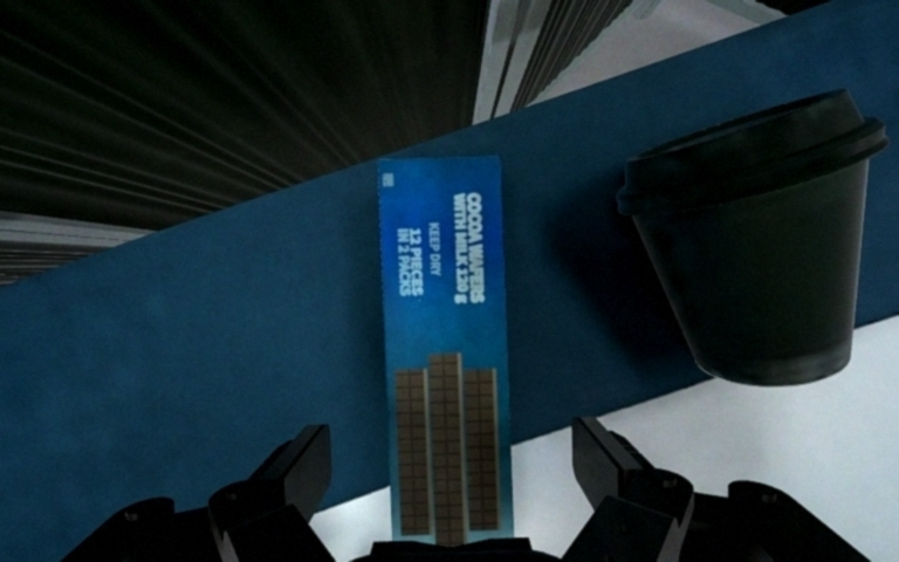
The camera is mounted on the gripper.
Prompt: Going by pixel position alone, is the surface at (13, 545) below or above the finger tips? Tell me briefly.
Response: In the 2D image, the surface at (13, 545) is below the finger tips.

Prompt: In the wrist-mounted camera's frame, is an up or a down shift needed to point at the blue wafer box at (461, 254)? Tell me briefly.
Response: Up in the wrist-cam view.

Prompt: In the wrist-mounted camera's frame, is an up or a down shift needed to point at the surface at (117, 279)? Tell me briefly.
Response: Up in the wrist-cam view.

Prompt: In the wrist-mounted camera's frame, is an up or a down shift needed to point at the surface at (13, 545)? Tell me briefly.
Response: Down in the wrist-cam view.

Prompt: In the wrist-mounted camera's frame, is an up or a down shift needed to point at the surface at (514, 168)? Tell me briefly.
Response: Up in the wrist-cam view.

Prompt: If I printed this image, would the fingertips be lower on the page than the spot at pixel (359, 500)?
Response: No.

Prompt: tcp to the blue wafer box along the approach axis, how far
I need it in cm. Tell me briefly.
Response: Something like 2.2 cm.

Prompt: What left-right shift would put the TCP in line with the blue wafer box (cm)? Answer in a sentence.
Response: It's 0.4 cm to the right.

